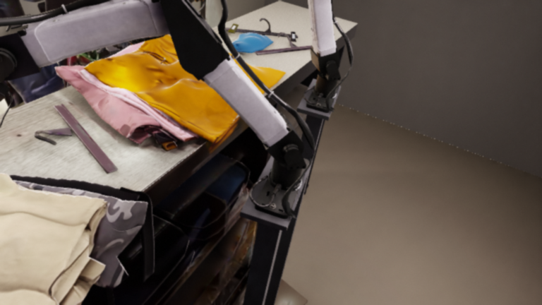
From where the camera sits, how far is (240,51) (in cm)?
144.3

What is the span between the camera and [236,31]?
1.603 meters

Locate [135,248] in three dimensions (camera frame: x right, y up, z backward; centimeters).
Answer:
(-40.4, -28.8, -119.4)

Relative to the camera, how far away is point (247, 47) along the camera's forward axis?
146.4 cm

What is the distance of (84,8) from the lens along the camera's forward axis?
1.736 feet

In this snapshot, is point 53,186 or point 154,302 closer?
point 53,186

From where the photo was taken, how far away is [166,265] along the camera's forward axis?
116.7 centimetres

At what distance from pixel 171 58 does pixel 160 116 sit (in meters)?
0.321

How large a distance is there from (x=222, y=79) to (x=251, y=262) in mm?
515

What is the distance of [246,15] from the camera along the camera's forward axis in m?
1.809

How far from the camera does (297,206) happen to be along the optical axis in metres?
1.445

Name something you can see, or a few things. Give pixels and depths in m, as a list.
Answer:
- dark purple hanger (68,121): 0.941 m
- dark plastic hangers (231,30): 1.566 m
- black garment (147,235): 0.850 m
- pale pink garment (158,115): 0.949 m

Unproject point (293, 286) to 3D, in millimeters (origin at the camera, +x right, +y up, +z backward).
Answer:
(117, -680, -2029)

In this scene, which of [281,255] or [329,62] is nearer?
[329,62]

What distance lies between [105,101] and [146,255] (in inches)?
14.85

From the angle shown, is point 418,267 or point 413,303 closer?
point 413,303

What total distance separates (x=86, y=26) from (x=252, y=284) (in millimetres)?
728

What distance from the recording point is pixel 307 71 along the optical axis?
1498mm
